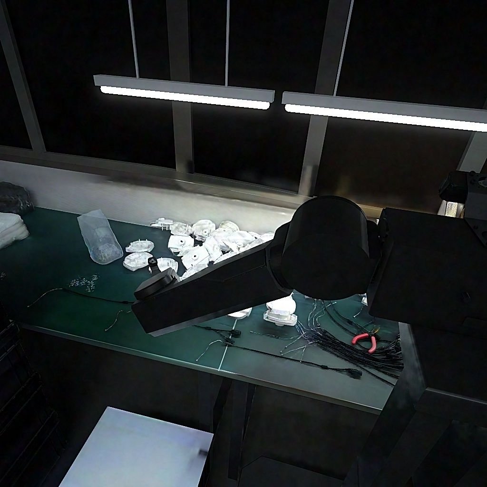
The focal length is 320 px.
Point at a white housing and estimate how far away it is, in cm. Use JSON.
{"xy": [134, 264], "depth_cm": 132.0}
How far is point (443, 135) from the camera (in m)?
1.222
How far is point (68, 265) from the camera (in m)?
1.313
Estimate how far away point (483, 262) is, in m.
0.360
